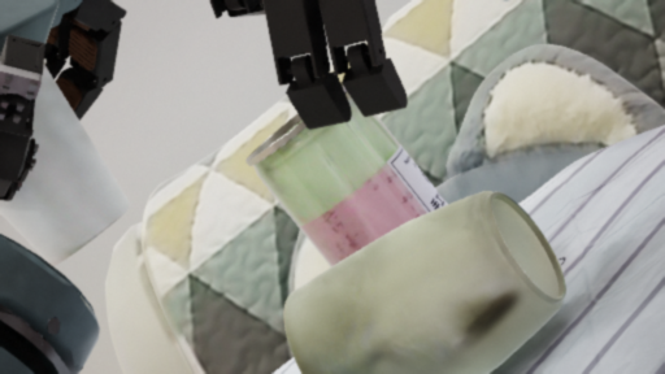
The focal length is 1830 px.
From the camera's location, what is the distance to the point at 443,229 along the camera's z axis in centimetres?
79.0

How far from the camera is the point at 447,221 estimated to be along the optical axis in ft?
2.60

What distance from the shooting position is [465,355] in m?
0.79

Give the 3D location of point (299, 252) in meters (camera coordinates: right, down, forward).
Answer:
(-0.031, 0.062, 1.723)

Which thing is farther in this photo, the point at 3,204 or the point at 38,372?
the point at 3,204

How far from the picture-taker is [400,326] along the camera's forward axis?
786 mm

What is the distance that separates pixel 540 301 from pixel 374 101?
4.62 inches

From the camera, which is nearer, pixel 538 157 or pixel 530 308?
pixel 530 308

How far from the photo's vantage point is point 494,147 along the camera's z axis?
1.64 metres

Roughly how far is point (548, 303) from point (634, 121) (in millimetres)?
833

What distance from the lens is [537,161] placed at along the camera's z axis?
1.61m

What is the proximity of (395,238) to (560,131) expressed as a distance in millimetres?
833

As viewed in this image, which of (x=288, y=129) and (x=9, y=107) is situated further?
(x=288, y=129)

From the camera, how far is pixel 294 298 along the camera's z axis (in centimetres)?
82.7

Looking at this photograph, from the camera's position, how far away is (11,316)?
21.08 inches

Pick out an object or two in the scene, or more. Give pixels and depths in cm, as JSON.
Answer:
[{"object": "pale green cup", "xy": [465, 312], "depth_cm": 78.0}]

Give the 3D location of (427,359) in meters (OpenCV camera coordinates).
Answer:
(0.041, 0.074, 0.789)

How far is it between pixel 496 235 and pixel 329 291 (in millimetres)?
82
